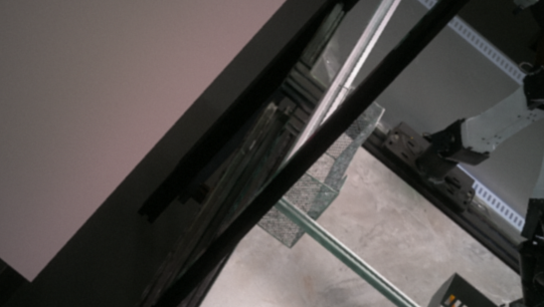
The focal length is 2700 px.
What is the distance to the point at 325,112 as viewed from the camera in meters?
4.403

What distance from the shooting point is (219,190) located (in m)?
4.857

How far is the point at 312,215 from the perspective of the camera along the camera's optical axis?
4362 mm

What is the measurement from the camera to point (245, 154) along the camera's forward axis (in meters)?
4.951

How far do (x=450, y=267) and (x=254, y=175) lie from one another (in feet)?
1.352

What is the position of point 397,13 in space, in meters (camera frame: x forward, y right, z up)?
(5.361, 0.248, 0.277)

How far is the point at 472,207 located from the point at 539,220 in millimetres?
430

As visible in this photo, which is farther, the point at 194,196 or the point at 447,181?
the point at 194,196

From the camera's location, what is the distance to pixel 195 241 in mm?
4768

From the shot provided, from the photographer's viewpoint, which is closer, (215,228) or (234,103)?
(215,228)

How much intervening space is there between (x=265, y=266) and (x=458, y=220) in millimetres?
523

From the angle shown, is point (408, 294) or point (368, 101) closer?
point (368, 101)

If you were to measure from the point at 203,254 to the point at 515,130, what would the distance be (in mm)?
811

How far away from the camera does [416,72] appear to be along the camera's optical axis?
208.08 inches

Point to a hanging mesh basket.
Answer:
[332, 186]

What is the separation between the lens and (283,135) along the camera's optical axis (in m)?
4.982

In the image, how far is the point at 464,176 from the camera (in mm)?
5167

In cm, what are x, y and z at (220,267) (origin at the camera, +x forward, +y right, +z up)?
(473.5, -9.1, -20.0)
